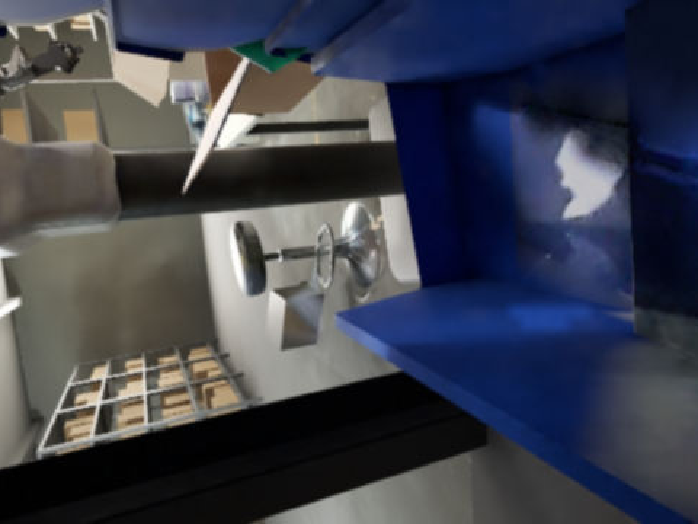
Input: the depth at pixel 6,159?
Output: Maybe 798 mm.
Input: Estimate the camera's range to pixel 258,255.
Output: 1906 mm or so.
Input: What is the depth value of pixel 528,122?
Output: I'd say 393 mm.
Input: Out of pixel 515,306 and pixel 644,360, which one is the farther away?
Output: The more distant is pixel 515,306.
Input: Looking at this photo, what's the depth of pixel 336,451?
Output: Estimated at 422 mm.
Input: From the camera, how far is pixel 384,418?
Output: Pixel 384,418 sits about 471 mm away.
